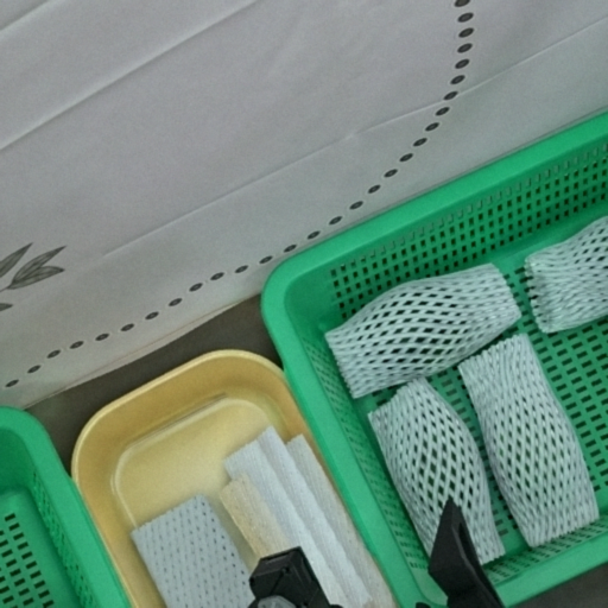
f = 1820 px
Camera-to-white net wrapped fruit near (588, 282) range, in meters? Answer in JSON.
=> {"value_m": 1.25}
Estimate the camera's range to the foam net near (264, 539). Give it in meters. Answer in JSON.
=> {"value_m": 1.23}
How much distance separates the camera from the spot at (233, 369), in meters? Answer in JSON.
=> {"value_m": 1.26}
